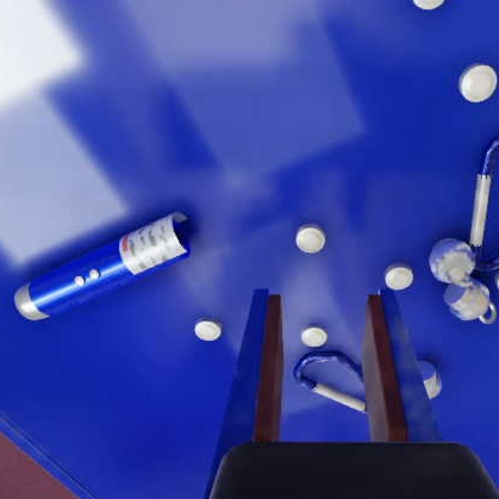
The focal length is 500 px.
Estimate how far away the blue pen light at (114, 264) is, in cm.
15.7
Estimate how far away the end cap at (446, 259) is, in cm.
14.4
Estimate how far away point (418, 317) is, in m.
0.173
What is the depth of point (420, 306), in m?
0.170
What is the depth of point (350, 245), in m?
0.156
